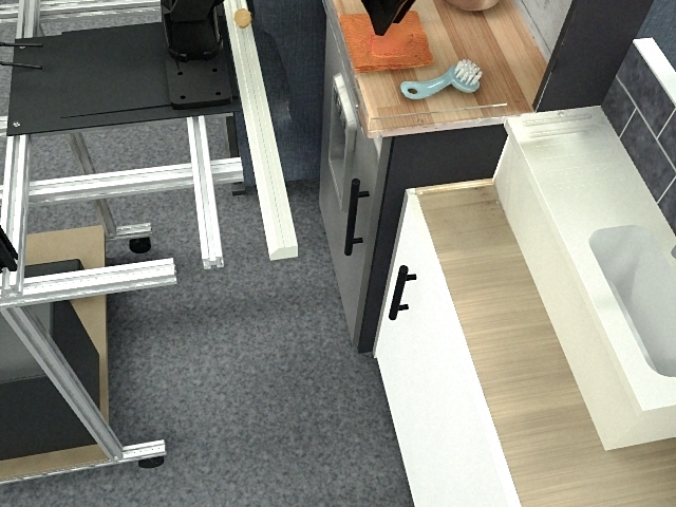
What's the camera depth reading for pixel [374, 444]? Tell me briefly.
Roughly 119.2 cm from the viewpoint.
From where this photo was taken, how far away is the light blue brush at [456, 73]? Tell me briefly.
That's 81.9 cm.
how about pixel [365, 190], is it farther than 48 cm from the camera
Yep.
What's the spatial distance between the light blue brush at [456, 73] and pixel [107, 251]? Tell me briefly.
I get 86.0 cm.
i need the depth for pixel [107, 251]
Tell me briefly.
That's 138.7 cm.
